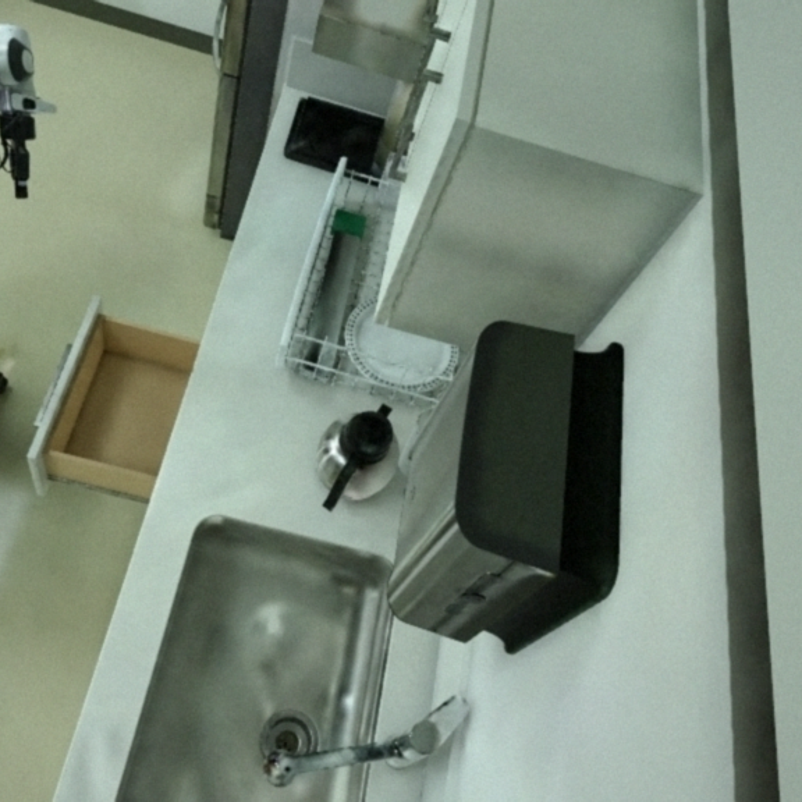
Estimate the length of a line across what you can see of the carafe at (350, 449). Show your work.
Physical size ~ 17.3 cm
Edge pixels: (338, 417), (369, 497)
Size in pixels = sqrt((369 - 338)**2 + (497 - 417)**2) = 86 px
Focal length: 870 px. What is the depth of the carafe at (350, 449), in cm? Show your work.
Distance = focal length * physical size / size in pixels = 870 * 17.3 / 86 = 175.0 cm
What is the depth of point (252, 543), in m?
1.826
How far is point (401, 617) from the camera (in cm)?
133.9
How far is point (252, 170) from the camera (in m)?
2.776
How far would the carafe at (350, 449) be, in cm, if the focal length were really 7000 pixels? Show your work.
Distance = focal length * physical size / size in pixels = 7000 * 17.3 / 86 = 1408.1 cm
